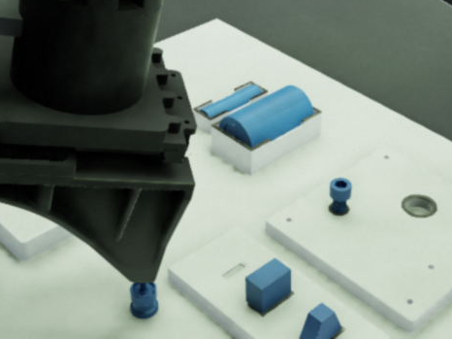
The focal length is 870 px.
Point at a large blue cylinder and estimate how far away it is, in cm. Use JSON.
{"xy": [239, 123], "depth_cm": 55.6}
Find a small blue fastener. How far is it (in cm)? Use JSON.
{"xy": [343, 190], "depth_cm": 50.9}
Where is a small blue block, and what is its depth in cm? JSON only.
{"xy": [325, 323], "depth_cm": 42.7}
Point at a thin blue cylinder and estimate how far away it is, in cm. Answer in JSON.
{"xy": [230, 102], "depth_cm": 61.0}
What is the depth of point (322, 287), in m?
0.479
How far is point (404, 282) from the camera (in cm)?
47.3
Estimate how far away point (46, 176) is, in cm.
35.2
